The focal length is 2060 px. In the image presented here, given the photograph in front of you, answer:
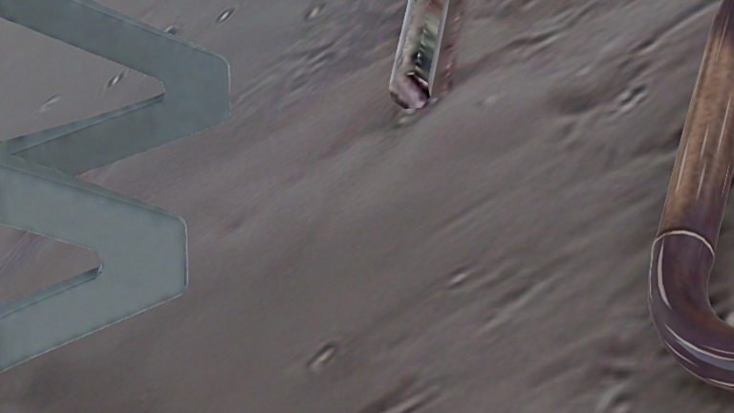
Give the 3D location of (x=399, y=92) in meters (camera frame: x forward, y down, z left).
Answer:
(1.013, -0.056, -0.016)

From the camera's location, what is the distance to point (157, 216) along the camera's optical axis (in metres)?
0.368

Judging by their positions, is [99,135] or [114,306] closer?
[114,306]

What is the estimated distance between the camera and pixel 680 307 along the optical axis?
71.1 centimetres

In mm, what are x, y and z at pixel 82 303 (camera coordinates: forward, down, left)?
(371, 17, 51)

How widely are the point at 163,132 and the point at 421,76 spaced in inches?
21.47

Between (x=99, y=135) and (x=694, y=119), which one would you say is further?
(x=694, y=119)

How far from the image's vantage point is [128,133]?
47.2 cm

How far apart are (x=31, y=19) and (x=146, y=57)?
27 millimetres

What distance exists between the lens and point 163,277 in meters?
0.371

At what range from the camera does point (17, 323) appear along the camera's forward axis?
37.0 centimetres

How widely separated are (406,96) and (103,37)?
1.823 ft

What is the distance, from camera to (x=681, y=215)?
75.5 cm

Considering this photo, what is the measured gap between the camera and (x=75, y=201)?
1.193 feet

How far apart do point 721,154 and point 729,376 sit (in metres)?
0.132

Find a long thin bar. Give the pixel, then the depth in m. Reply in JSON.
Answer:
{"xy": [417, 57], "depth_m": 1.019}

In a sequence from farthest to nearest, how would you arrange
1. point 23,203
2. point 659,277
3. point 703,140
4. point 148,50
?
1. point 703,140
2. point 659,277
3. point 148,50
4. point 23,203

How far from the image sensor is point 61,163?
47.5 cm
